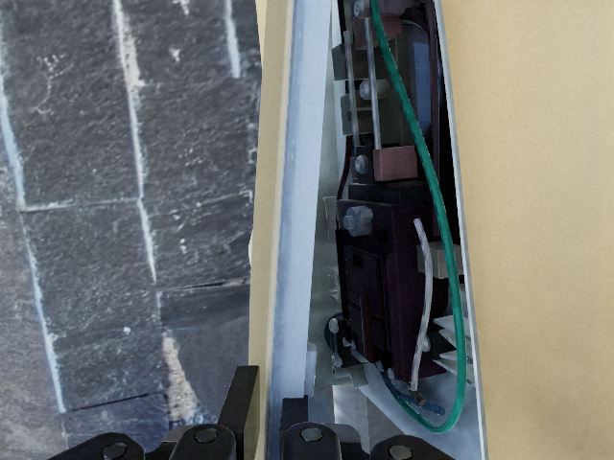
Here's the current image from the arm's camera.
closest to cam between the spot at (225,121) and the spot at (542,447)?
spot at (542,447)
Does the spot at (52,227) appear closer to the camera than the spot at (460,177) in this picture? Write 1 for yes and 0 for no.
0
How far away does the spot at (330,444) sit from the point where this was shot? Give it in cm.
10.8
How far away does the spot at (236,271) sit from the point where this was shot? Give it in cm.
59.2
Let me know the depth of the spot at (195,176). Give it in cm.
56.1
